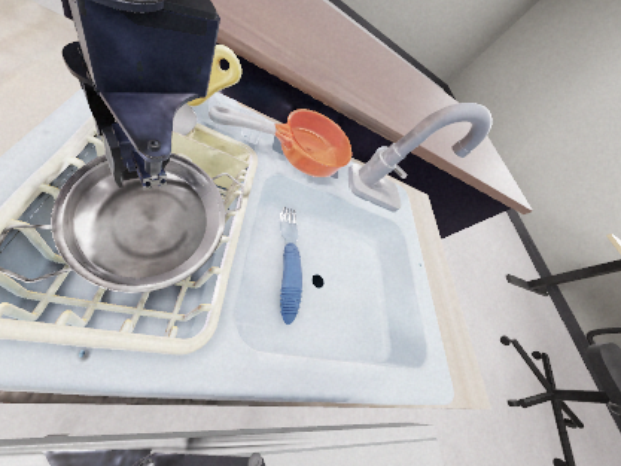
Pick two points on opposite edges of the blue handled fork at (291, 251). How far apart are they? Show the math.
True size: about 13.2 cm
Edges: (291, 208), (291, 323)
Apparent size = 323 - 208 = 115 px
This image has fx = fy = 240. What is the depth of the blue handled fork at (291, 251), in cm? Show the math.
Distance from the camera = focal length * true size / apparent size = 240 * 13.2 / 115 = 27.5 cm
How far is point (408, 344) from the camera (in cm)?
27.3
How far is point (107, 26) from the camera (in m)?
0.09
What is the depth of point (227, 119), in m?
0.22
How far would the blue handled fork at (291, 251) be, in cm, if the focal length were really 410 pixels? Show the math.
Distance from the camera = focal length * true size / apparent size = 410 * 13.2 / 115 = 47.1 cm
